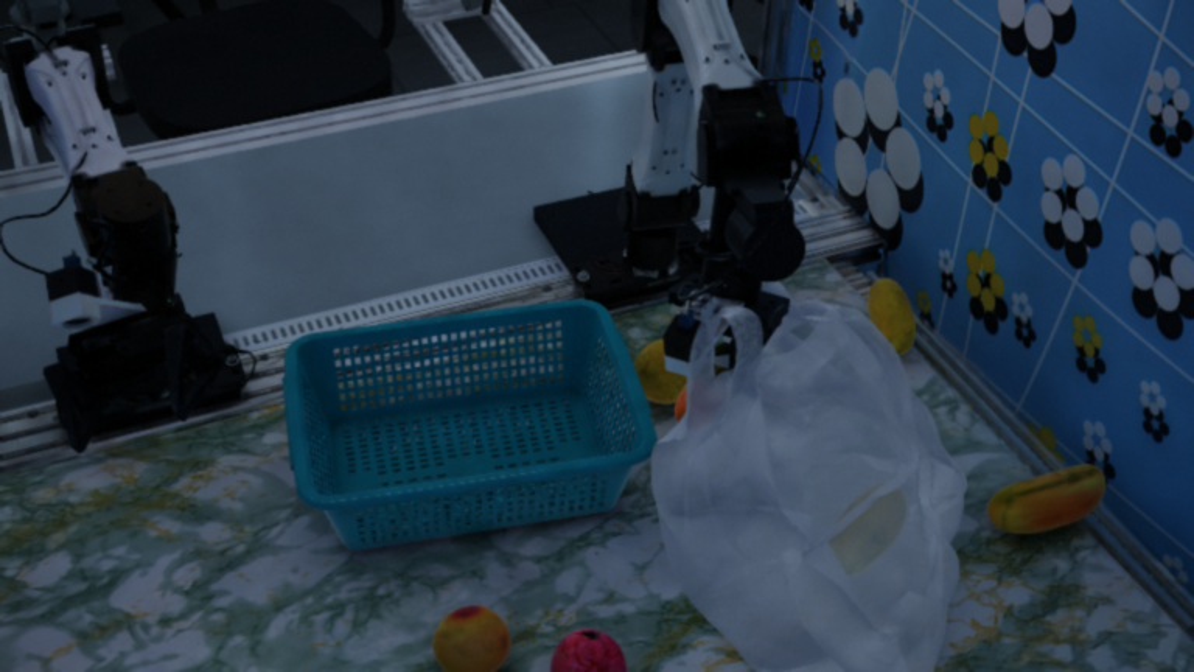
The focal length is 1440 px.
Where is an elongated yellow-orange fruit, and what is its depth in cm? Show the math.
Pixel: (1033, 501)
Edges: (990, 518), (1105, 485)
Size in the image = √((1105 - 990)² + (518 - 485)²) = 120 px
True size ≈ 12.4 cm
Distance from the camera = focal length × true size / size in the image = 1440 × 12.4 / 120 = 148.8 cm
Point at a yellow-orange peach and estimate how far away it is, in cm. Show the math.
Pixel: (476, 651)
Edges: (434, 638), (511, 638)
Size in the image = 511 - 434 = 77 px
True size ≈ 7.0 cm
Distance from the camera = focal length × true size / size in the image = 1440 × 7.0 / 77 = 130.9 cm
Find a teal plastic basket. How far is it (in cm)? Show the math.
Pixel: (313, 363)
Edges: (289, 448), (645, 393)
Size in the image = √((645 - 289)² + (448 - 393)²) = 360 px
True size ≈ 35.8 cm
Distance from the camera = focal length × true size / size in the image = 1440 × 35.8 / 360 = 143.2 cm
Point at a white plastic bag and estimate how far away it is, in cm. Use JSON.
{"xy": [843, 459], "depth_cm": 129.3}
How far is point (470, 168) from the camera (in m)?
1.990
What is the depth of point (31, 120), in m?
1.509
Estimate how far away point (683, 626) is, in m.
1.373
